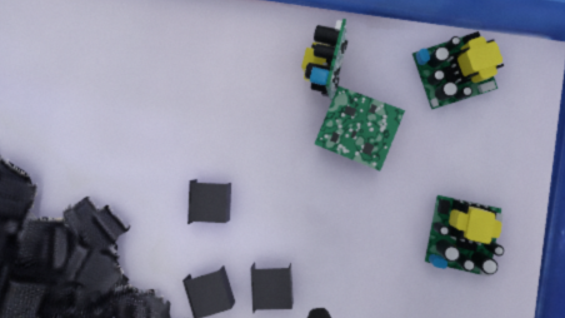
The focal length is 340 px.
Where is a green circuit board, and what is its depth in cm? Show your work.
Pixel: (361, 142)
Opposite edges: (326, 113), (392, 140)
Apparent span = √((392 - 326)² + (140 - 113)²) = 71 px
Actual span ≈ 3.5 cm
Distance = focal length · actual span / apparent span = 340 · 3.5 / 71 = 16.8 cm
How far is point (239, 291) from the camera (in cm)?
19.3
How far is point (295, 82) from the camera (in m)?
0.193
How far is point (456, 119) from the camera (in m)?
0.184
